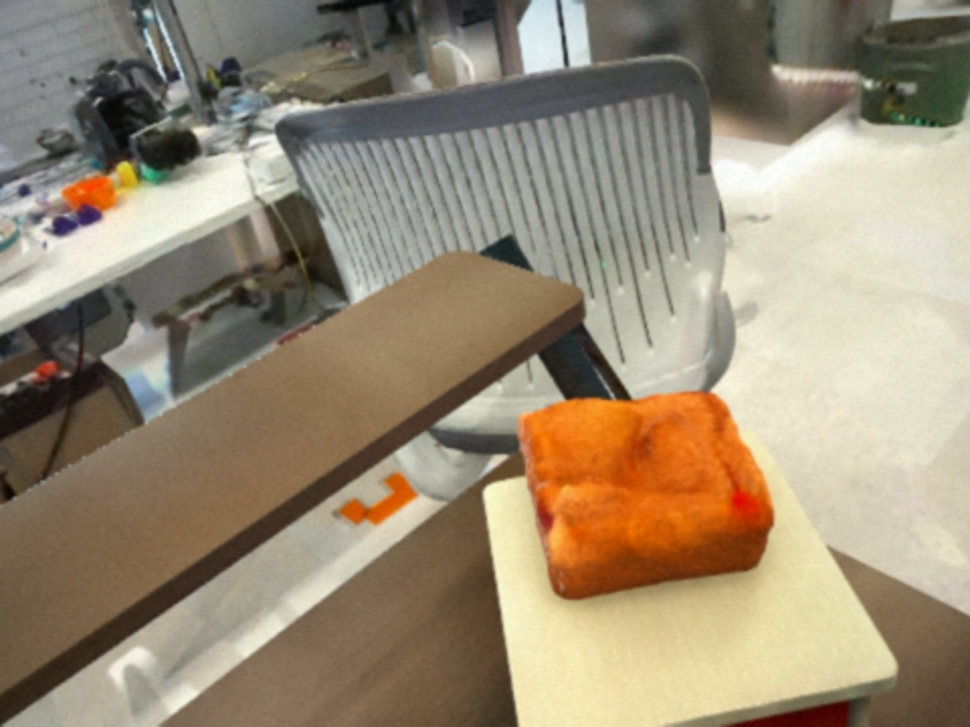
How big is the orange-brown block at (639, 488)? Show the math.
Physical size ≈ 9.7 cm
Edge pixels: (533, 507), (759, 467)
Size in pixels = sqrt((759 - 533)^2 + (507 - 467)^2) = 230 px
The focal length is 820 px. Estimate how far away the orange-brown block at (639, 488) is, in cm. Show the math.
Depth = focal length * physical size / size in pixels = 820 * 9.7 / 230 = 34.6 cm
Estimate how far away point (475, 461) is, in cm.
107.5
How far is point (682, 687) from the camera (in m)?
0.320
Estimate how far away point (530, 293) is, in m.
0.558
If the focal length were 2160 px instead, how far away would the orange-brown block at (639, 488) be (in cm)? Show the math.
Depth = focal length * physical size / size in pixels = 2160 * 9.7 / 230 = 91.1 cm
